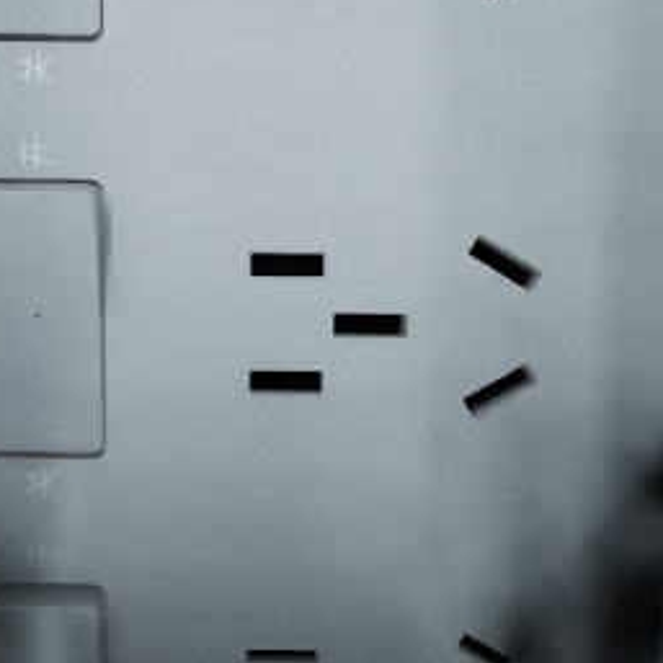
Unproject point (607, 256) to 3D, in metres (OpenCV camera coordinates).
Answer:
(0.029, -0.008, 0.086)

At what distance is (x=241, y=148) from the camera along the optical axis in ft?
0.274

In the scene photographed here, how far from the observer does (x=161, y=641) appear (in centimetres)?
8.6

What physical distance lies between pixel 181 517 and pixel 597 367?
0.159ft

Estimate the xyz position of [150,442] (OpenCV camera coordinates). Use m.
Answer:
(-0.020, 0.012, 0.085)

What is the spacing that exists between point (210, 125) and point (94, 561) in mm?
49

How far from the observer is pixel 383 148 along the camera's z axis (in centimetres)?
8.4

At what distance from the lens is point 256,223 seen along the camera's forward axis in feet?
0.276

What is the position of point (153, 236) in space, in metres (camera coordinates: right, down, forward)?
(-0.019, -0.010, 0.084)

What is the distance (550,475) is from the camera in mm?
87

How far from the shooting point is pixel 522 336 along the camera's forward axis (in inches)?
3.39

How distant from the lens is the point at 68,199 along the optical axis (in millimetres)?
80

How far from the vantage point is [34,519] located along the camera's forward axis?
85 millimetres

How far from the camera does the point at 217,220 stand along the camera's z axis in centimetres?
8.4
